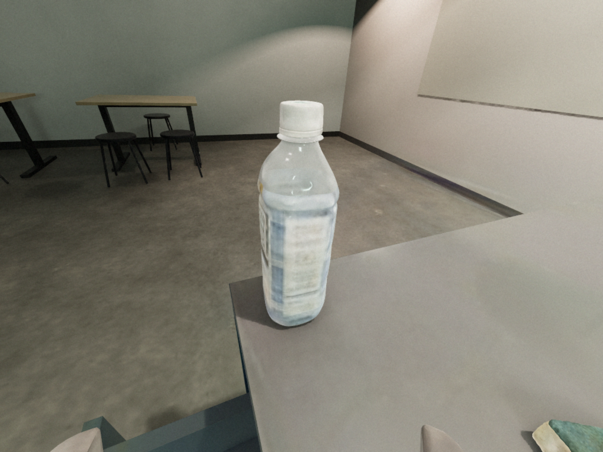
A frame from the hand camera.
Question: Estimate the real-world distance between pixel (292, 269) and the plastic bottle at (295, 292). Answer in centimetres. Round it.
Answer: Close to 3 centimetres.

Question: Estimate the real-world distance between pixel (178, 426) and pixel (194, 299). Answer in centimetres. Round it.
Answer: Close to 112 centimetres.

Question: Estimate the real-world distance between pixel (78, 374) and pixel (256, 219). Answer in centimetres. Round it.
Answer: Close to 137 centimetres.

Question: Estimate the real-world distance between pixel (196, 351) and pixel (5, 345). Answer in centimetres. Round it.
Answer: Close to 83 centimetres.

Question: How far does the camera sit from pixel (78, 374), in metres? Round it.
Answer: About 0.98 metres from the camera.

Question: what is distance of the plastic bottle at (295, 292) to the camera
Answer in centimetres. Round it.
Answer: The depth is 21 centimetres.

